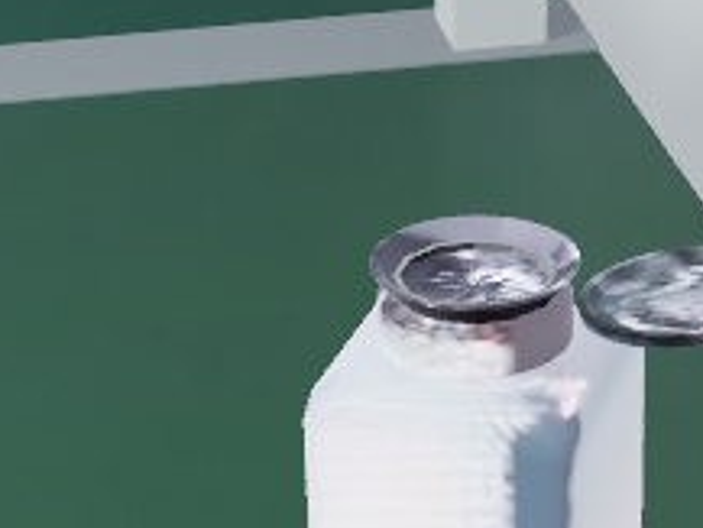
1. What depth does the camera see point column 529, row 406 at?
582 mm.
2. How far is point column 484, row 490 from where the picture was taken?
586 mm.
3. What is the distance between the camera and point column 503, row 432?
580 mm.
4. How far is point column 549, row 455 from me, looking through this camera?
578 mm.
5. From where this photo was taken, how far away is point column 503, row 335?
584 mm.
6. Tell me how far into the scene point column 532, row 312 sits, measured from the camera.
589 mm.
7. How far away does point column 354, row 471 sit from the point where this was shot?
595 mm.
